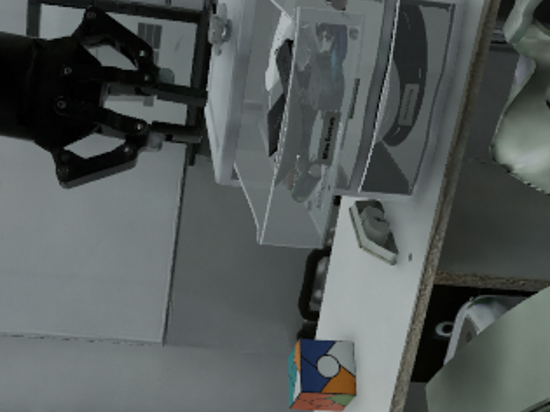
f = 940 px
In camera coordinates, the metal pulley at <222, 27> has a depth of 76 centimeters.
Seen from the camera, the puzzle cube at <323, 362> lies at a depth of 95 centimeters.
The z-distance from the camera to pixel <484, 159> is 200 centimeters.
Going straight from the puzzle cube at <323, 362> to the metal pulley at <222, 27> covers 37 centimeters.
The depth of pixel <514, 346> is 26 centimeters.
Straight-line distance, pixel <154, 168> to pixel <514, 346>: 169 centimeters.
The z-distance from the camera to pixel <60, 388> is 191 centimeters.
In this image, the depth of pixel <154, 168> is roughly 192 centimeters.
